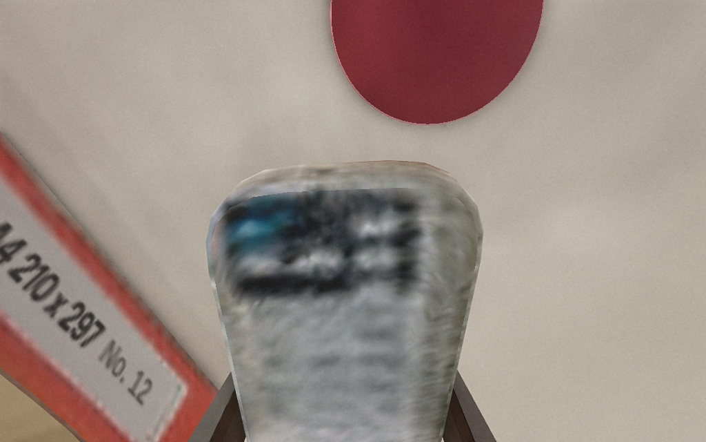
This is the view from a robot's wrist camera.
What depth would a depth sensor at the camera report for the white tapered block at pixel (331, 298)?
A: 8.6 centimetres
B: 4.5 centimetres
A
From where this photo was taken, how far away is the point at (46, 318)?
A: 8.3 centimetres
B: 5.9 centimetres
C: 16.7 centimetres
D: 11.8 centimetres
C
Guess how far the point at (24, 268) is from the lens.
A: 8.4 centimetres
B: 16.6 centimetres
B
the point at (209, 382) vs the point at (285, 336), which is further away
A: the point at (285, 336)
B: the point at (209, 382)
B
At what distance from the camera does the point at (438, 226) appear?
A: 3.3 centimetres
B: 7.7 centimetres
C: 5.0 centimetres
B
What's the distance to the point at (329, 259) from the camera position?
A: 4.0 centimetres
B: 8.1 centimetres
B
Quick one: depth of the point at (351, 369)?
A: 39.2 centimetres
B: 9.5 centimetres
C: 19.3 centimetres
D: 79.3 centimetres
B
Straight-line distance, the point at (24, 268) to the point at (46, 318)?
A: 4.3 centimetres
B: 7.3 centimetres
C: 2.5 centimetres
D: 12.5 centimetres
C
